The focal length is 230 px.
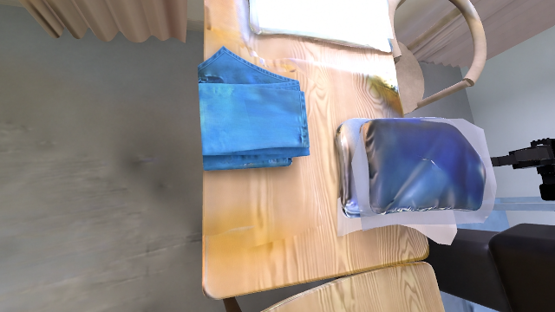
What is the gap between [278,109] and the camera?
1.722 feet

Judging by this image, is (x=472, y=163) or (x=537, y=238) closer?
(x=537, y=238)

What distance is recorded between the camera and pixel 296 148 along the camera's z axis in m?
0.53

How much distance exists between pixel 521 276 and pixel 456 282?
185mm

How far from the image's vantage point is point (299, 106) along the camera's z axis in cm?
53.9

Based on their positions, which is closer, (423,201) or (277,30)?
(423,201)

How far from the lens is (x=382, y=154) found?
1.844 ft

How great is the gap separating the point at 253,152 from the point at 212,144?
8.6 centimetres

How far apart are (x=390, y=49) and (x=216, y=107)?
597mm

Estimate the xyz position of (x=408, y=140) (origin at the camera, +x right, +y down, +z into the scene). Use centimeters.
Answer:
(33.4, -3.9, 59.1)

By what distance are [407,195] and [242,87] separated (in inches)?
18.29

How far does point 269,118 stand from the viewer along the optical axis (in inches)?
20.27

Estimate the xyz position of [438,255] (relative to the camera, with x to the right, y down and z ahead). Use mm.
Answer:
(492, 303, 706)

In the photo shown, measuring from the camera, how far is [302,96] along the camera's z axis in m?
0.55

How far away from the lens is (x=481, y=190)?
0.60 meters

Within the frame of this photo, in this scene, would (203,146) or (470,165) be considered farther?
(470,165)

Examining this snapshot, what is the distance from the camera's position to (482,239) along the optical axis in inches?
24.61

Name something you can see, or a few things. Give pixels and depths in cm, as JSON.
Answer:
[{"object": "wooden chair", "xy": [414, 77], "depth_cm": 118.3}, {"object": "blue jeans", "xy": [239, 125], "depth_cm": 49.5}]
